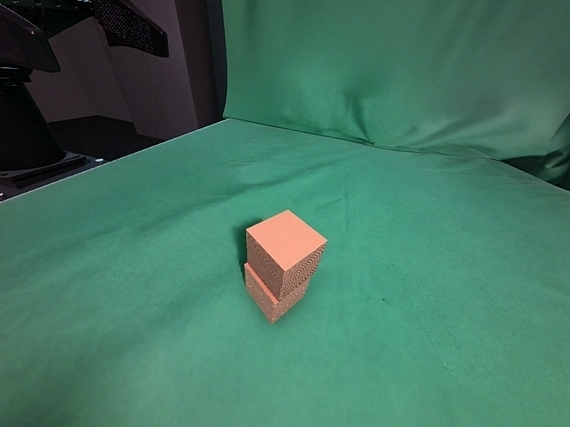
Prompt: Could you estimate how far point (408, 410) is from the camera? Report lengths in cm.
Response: approximately 8.8 cm

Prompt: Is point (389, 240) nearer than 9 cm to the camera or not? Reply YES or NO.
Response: NO

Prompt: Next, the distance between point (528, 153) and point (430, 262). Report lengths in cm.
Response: approximately 50.4 cm

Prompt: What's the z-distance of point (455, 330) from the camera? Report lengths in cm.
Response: approximately 12.0 cm

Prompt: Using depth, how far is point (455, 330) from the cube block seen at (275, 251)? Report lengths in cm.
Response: approximately 14.1 cm

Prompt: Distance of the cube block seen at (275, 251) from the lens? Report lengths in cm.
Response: approximately 8.1 cm

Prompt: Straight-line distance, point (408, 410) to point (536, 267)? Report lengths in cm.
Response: approximately 21.2 cm

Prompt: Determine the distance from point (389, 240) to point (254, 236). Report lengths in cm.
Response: approximately 15.6 cm

